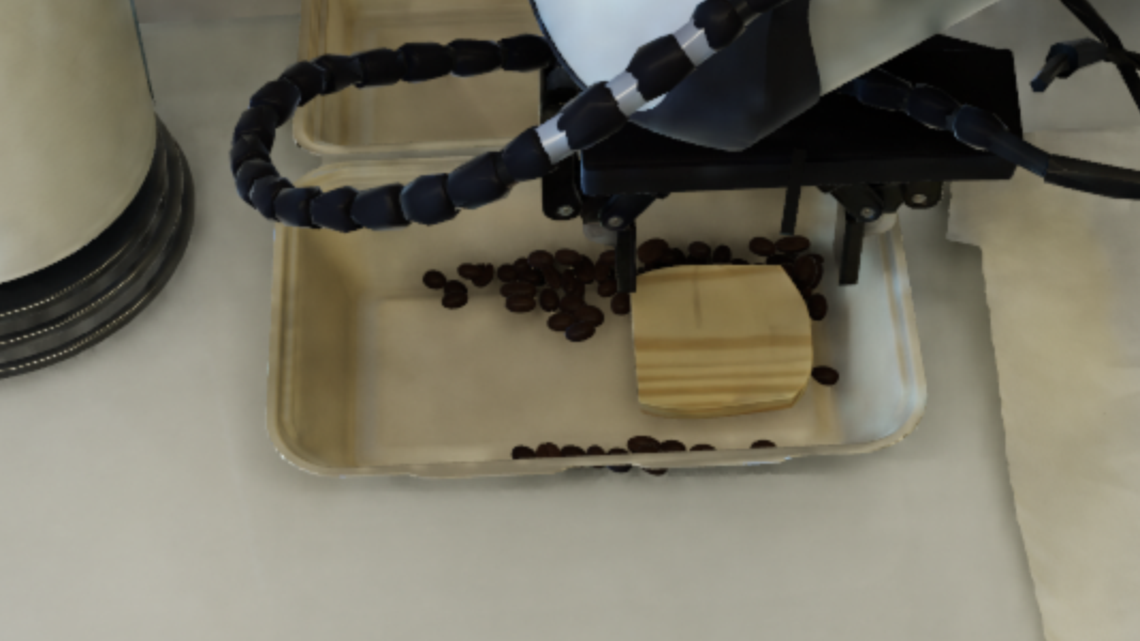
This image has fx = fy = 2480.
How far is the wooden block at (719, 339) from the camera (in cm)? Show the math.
Real span ≈ 6.7 cm
Opposite edges: (634, 346), (810, 333)
Span in pixels = sqrt((810 - 634)^2 + (346 - 333)^2) = 176 px
Depth = focal length * real span / span in pixels = 2480 * 6.7 / 176 = 94.4 cm
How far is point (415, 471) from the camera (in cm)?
86.6
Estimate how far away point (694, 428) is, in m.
0.929
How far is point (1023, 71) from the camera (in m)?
1.053
